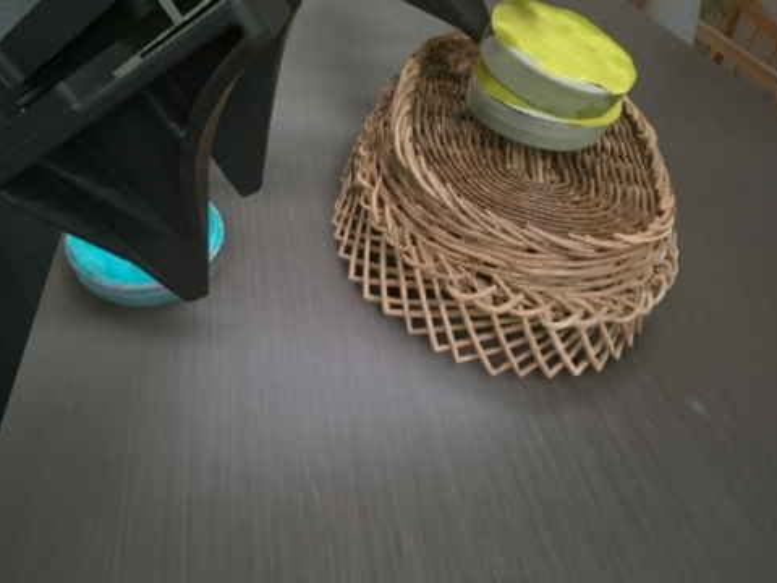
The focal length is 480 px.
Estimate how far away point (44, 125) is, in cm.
12.1
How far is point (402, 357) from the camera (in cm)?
26.9
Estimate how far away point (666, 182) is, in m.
0.28
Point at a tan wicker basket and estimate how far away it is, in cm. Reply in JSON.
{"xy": [523, 224], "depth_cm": 24.3}
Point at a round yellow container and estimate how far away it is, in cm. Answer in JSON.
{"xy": [568, 52], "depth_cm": 27.7}
